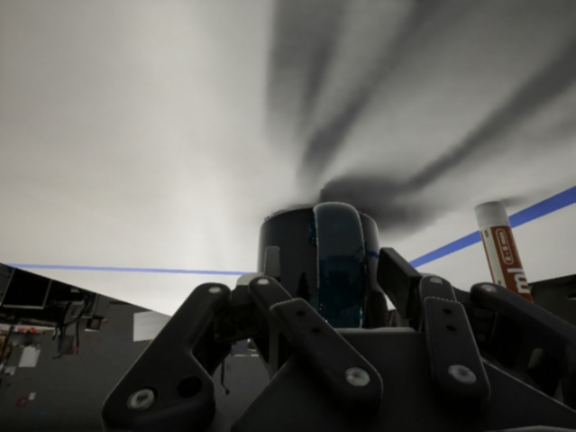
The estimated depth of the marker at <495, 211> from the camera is 19.4 centimeters.
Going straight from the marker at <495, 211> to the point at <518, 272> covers 4.0 centimeters.
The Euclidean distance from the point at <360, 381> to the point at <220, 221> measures 18.4 centimeters.
